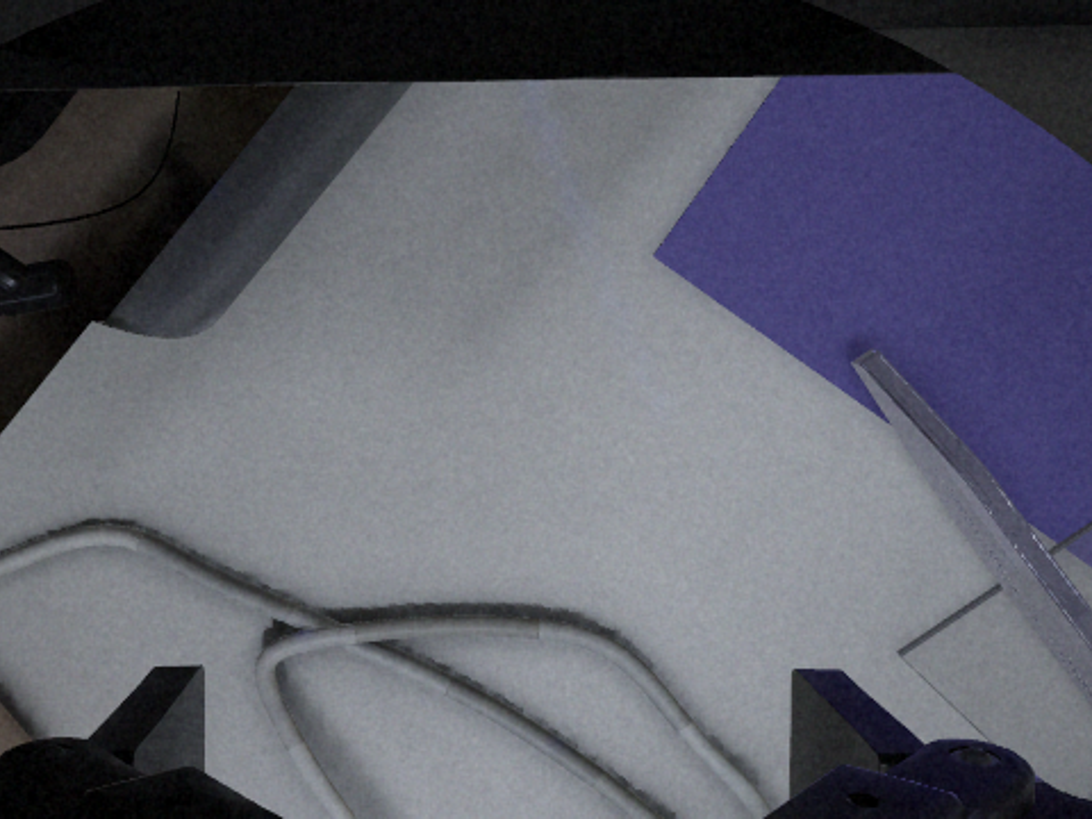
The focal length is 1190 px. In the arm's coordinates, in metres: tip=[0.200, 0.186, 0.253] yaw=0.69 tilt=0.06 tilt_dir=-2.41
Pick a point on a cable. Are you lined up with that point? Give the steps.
Cable: pixel (12, 560)
Going straight down, the gripper lands at: (506, 485)
Offset right in the image ~ -0.182 m
Offset up in the image ~ -0.027 m
Image right, in the arm's axes = (cos(yaw), sin(yaw)) = (cos(0.69), sin(0.69)) = (0.771, 0.637)
Image up, in the arm's axes = (-sin(yaw), cos(yaw)) = (-0.637, 0.771)
Move = offset right * image right + offset up * image up = -0.182 * (0.771, 0.637) + (-0.027) * (-0.637, 0.771) = (-0.123, -0.137) m
New position = tip + move = (0.200, 0.186) + (-0.123, -0.137) = (0.077, 0.049) m
Distance to move = sqrt((-0.123)**2 + (-0.137)**2) = 0.184 m
Lined up (within 0.02 m)? 0.184 >= 0.02, so no
